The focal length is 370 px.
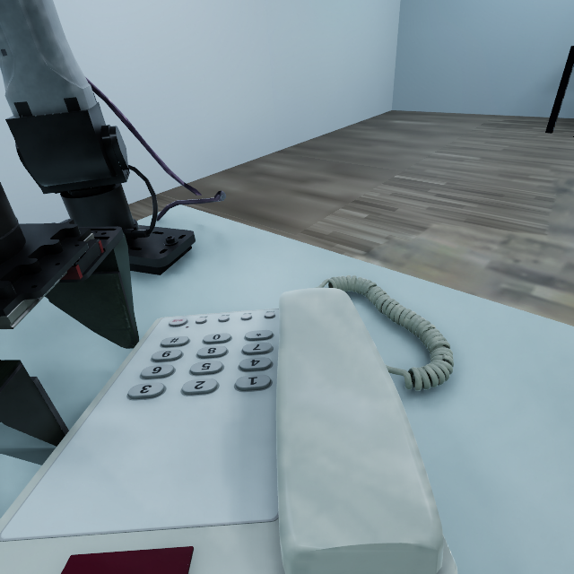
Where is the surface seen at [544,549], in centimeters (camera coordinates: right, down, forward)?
(11.7, 11.9, 16.7)

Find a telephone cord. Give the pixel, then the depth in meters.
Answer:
(430, 337), 0.267 meters

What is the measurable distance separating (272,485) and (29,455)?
0.417 feet

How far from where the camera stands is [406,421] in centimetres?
12.7

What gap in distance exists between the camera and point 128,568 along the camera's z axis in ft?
0.362

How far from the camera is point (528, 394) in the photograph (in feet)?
0.777

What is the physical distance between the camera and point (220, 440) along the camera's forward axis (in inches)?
6.30

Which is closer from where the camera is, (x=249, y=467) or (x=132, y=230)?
(x=249, y=467)

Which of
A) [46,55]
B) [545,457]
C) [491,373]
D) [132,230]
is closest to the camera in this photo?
[545,457]

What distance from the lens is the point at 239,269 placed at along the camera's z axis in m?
0.394

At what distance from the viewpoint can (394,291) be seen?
342 millimetres

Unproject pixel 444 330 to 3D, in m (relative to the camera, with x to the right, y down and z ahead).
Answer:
(0.125, 0.034, 0.292)

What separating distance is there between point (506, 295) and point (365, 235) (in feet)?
2.610

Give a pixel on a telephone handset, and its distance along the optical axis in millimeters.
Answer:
(379,502), 105 millimeters

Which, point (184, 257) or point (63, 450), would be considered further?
point (184, 257)

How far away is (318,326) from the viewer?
0.589 feet

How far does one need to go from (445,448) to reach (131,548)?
168mm

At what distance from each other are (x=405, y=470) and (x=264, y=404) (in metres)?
0.085

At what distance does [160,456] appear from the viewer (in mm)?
154
